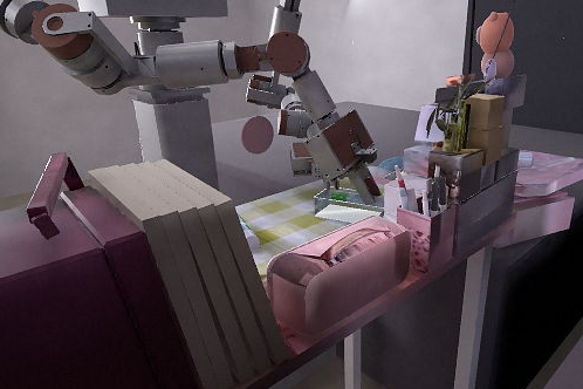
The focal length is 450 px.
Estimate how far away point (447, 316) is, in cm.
112.7
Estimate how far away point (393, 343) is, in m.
1.300
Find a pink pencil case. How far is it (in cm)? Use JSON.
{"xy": [341, 267], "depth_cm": 54.4}
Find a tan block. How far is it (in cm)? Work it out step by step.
Pixel: (492, 106)
Endpoints: (484, 93), (484, 130)
Span in pixels = 130 - 93 = 37 px
Physical span: about 6.0 cm
Depth = focal length * physical span / span in pixels = 450 * 6.0 / 37 = 73.0 cm
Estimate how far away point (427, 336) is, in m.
1.196
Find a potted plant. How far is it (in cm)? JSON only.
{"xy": [460, 182], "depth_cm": 68.6}
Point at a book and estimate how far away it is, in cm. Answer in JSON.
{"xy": [221, 205], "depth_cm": 40.1}
